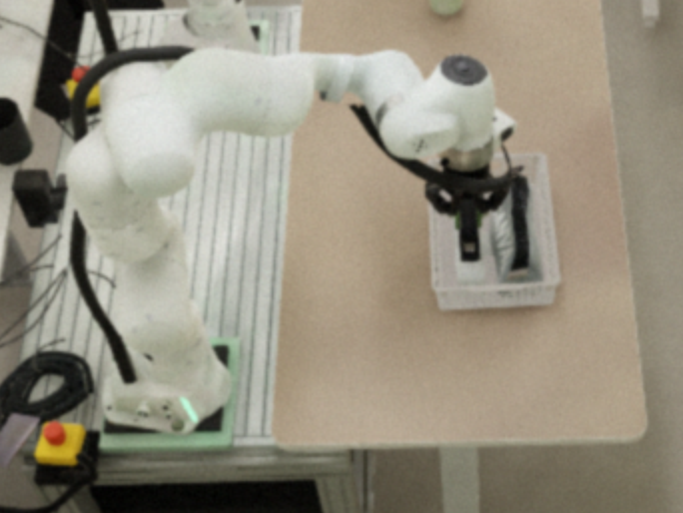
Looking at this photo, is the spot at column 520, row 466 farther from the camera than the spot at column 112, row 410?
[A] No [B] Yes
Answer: [B]
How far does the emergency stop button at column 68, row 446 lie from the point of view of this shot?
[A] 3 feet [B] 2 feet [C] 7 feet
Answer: [C]
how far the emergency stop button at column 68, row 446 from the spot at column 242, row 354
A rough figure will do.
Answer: 1 foot
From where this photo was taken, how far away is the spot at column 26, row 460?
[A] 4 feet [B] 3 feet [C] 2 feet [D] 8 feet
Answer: [D]
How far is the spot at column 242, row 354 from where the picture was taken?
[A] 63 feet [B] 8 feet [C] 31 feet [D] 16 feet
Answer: [B]
